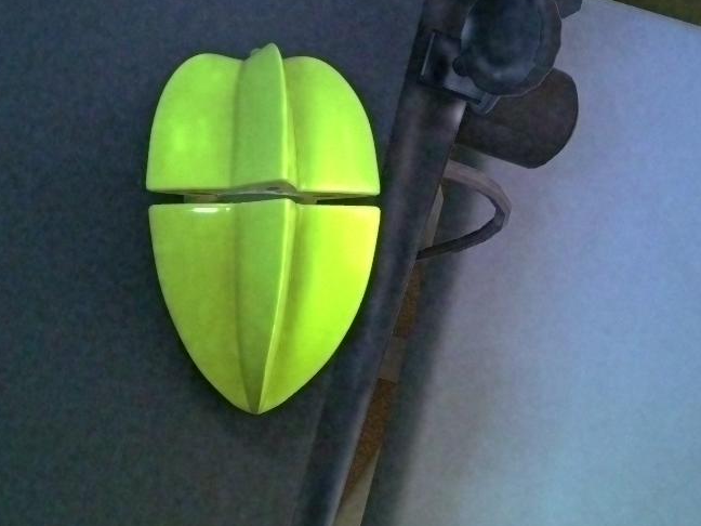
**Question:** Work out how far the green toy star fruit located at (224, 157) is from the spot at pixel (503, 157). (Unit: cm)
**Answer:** 12.2

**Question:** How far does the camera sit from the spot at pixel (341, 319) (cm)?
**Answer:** 16.8

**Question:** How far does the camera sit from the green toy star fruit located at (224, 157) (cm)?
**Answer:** 16.0

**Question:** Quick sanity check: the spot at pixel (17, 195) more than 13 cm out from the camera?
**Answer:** yes

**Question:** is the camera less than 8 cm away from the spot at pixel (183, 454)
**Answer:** no

